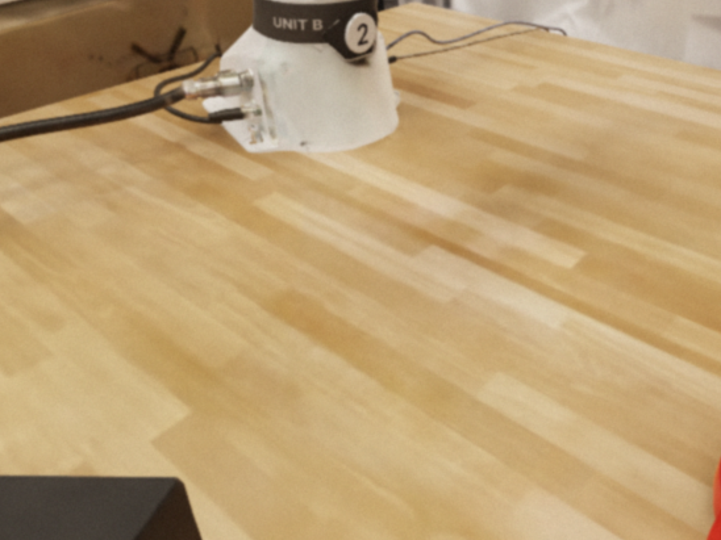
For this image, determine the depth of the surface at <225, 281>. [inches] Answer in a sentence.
The estimated depth of the surface at <225, 281> from the camera is 19.6 in.
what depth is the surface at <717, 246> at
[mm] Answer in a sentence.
The surface at <717, 246> appears at a camera distance of 473 mm.
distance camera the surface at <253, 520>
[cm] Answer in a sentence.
The distance between the lens and the surface at <253, 520> is 33.6 cm.
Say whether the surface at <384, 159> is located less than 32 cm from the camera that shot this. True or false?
False.
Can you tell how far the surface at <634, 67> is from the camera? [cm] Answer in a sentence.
In this image, the depth of the surface at <634, 67> is roughly 80.1 cm.
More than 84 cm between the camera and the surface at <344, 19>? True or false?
False.
